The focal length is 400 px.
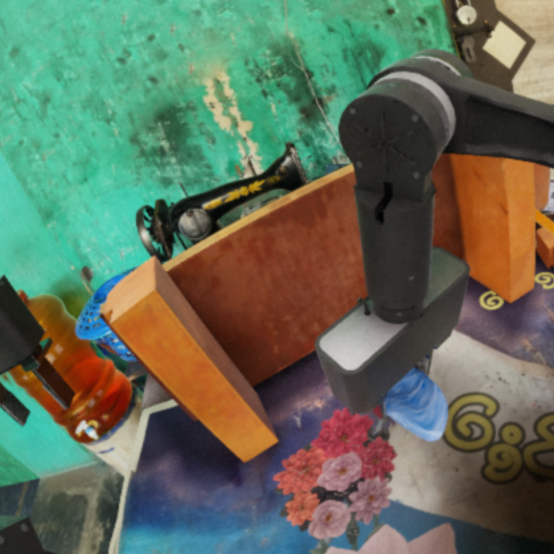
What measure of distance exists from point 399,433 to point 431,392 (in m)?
0.08

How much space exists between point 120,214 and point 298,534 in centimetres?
100.6

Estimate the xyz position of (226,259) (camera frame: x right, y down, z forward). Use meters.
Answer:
(-0.058, -0.020, 0.463)

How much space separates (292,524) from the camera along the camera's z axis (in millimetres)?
375

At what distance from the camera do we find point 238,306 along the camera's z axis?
1.617 ft

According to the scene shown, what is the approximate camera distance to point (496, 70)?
1052 millimetres

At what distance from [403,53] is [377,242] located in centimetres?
93.8

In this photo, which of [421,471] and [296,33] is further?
[296,33]

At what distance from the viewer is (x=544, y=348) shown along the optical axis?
0.42m

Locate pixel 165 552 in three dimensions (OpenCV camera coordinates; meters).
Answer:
(-0.150, 0.326, 0.399)

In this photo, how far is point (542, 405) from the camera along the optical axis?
360mm

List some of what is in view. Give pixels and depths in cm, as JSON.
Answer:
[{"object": "sewing machine hand wheel", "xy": [155, 233], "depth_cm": 83.6}, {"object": "black sewing machine", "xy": [225, 198], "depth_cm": 82.2}]

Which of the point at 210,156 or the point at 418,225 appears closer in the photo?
the point at 418,225

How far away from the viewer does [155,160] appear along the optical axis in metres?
1.05

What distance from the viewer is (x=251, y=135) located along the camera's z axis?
1.04m

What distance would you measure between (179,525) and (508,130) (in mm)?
525

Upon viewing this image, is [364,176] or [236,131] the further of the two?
[236,131]

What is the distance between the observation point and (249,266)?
18.72 inches
